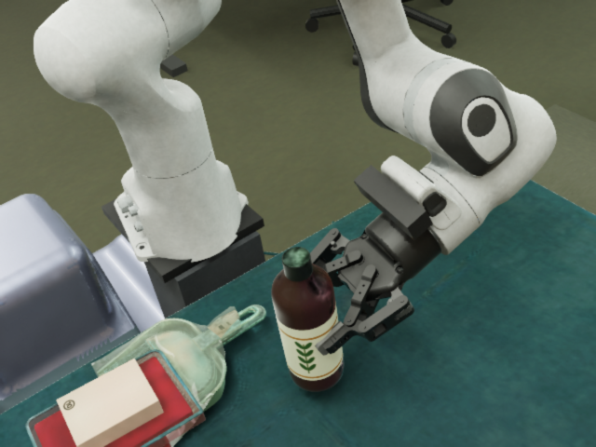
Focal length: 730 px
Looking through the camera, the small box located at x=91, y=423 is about 58.6 centimeters away.
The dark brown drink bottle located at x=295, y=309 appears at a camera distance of 72.1 centimeters.
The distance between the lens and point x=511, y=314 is 90.2 centimeters.
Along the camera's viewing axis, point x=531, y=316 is 89.6 centimeters out.
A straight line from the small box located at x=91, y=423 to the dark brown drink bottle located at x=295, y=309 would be 22.5 centimeters long.
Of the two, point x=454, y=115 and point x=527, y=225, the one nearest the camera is point x=454, y=115.
